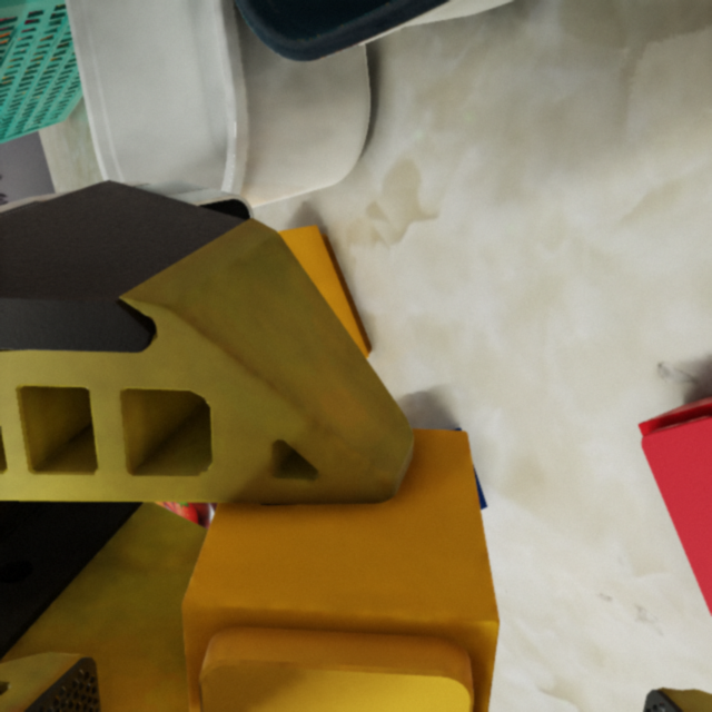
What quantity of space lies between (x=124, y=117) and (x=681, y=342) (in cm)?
28.8

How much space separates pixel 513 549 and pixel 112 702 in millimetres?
207

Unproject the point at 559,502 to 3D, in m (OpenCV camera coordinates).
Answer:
(0.068, 0.049, 0.267)

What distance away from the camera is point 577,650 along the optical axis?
276 mm

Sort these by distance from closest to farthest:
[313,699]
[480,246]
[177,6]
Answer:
[313,699] → [480,246] → [177,6]

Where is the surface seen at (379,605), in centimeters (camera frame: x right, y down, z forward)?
(0.2, 2.5, 7.9)

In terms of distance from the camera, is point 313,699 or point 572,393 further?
point 572,393

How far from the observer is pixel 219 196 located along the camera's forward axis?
7.13 inches

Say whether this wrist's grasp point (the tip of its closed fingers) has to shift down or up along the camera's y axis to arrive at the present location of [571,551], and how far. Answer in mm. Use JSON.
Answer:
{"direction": "down", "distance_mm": 26}

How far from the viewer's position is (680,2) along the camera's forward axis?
19.1 centimetres

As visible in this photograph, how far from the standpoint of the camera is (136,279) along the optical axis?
0.291 feet

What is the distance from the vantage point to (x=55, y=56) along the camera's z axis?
0.471 m

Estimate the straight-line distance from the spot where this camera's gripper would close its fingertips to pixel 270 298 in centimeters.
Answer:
4.9

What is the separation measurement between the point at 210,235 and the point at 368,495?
0.134ft

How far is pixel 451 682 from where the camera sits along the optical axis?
0.075m

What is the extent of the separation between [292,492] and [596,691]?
22.4cm

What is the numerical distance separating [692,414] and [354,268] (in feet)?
0.581

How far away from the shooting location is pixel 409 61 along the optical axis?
0.279 meters

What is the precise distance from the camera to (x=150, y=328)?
84 mm

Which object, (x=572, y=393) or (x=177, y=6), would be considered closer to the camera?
(x=572, y=393)

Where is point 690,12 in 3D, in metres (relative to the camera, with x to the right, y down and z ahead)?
(0.080, -0.082, 0.190)

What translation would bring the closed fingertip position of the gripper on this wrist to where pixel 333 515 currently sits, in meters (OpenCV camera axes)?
(-0.004, -0.021, 0.005)

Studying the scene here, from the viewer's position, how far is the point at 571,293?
0.791 feet

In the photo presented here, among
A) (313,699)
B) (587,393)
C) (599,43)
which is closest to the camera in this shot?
(313,699)

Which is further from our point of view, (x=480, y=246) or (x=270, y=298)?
(x=480, y=246)

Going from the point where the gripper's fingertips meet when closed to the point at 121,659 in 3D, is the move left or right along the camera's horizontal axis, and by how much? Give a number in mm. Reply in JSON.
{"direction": "left", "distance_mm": 36}

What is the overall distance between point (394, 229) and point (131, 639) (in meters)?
0.216
